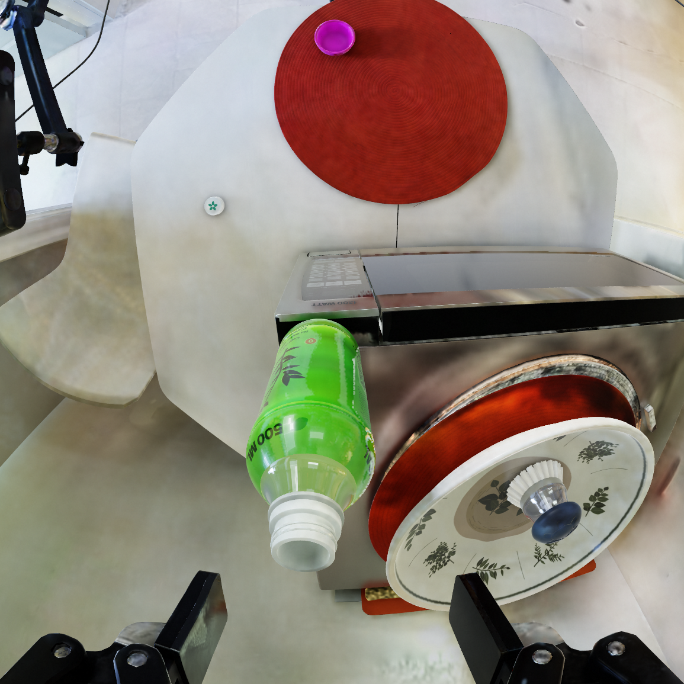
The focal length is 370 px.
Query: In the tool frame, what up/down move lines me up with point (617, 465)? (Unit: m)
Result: 0.08 m down
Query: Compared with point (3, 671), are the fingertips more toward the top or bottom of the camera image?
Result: top
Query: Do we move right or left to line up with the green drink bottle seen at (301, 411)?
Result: left
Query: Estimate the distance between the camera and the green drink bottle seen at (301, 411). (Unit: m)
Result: 0.17 m
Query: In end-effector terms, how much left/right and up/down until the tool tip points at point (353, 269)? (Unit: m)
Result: 0.02 m right / 0.16 m up
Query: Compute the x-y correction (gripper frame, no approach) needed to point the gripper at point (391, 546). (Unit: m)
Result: 0.05 m right / 0.12 m down
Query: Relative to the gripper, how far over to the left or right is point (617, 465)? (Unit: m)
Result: 0.34 m right
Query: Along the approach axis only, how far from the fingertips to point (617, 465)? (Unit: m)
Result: 0.23 m
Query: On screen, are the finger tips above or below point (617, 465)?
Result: below
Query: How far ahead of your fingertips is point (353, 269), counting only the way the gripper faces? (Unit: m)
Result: 0.35 m
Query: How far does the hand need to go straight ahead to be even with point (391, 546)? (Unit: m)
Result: 0.21 m
